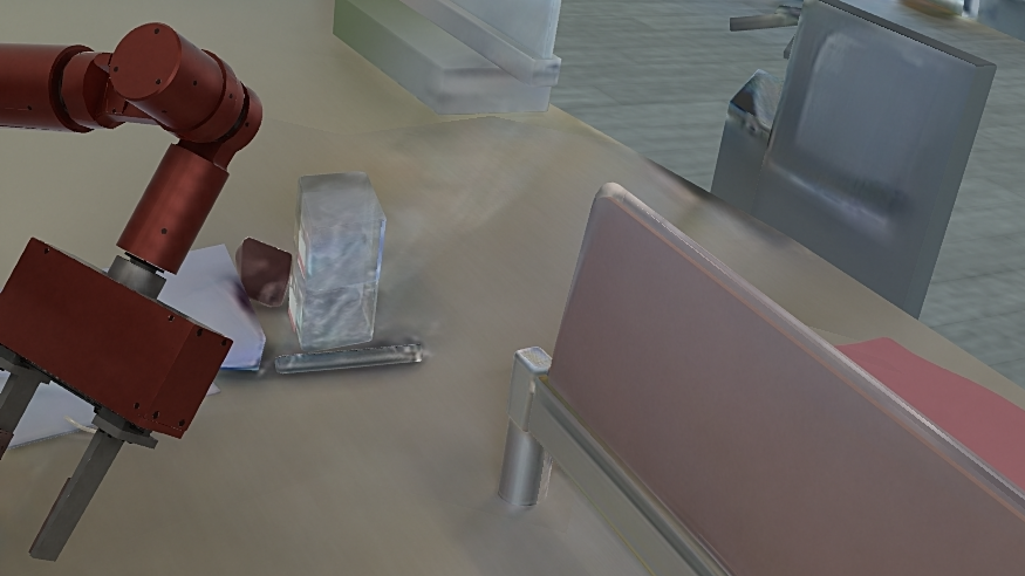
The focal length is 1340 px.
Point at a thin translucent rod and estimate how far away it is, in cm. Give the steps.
Position in the image: (293, 363)
Opposite edges: (275, 365), (422, 352)
Span in pixels = sqrt((422 - 275)**2 + (365 - 352)**2) = 148 px
True span ~ 14.5 cm
Distance from the camera = focal length * true span / span in pixels = 1340 * 14.5 / 148 = 131.3 cm
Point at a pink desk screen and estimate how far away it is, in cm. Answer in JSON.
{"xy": [690, 392], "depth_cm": 90.6}
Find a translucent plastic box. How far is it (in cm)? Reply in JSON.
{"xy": [339, 273], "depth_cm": 129.5}
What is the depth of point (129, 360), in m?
0.860
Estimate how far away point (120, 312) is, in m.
0.874
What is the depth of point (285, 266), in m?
1.400
